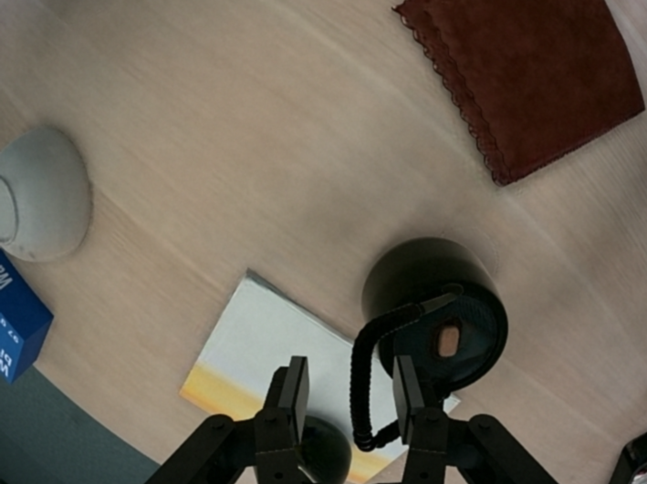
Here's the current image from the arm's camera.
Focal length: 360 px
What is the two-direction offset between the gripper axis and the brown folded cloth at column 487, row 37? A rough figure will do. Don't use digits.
right by four inches; up by seven inches
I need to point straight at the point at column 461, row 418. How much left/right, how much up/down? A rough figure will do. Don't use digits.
right by four inches; down by six inches
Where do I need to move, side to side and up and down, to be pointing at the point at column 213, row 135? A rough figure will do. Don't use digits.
left by four inches; up by four inches
